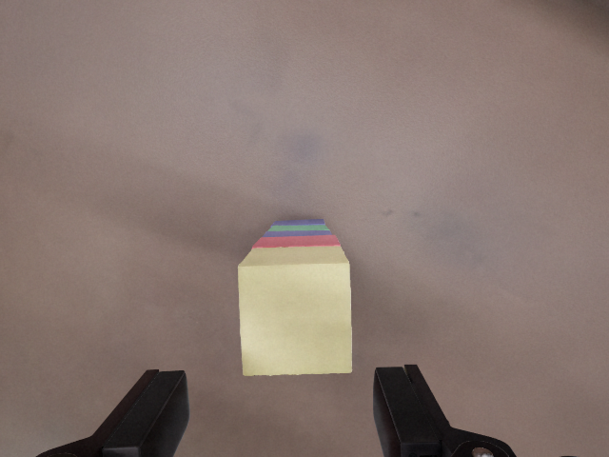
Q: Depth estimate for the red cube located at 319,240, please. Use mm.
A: ~305 mm
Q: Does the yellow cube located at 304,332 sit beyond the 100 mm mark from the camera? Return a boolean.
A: true
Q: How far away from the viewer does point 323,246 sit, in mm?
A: ~280 mm
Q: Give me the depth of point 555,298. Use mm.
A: ~520 mm
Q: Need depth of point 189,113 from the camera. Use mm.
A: ~499 mm
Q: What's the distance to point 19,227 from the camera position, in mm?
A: ~514 mm
